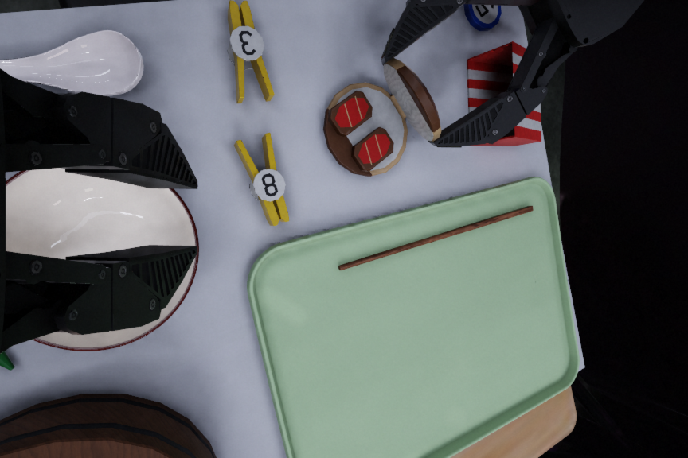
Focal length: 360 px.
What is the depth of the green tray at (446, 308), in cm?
38.7
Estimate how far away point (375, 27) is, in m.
0.34
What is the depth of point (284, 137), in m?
0.32
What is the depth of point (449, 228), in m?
0.38
